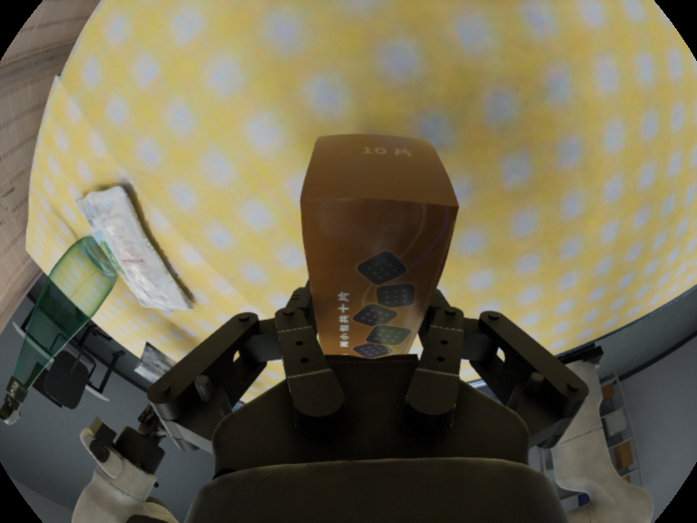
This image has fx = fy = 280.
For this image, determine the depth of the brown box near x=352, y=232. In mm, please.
84 mm
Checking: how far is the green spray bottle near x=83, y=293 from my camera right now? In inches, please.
9.5 in
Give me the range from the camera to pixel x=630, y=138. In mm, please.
137 mm
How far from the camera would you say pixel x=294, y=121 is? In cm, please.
18.0 cm
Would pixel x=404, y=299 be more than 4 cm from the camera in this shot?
yes
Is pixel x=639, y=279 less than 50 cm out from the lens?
yes
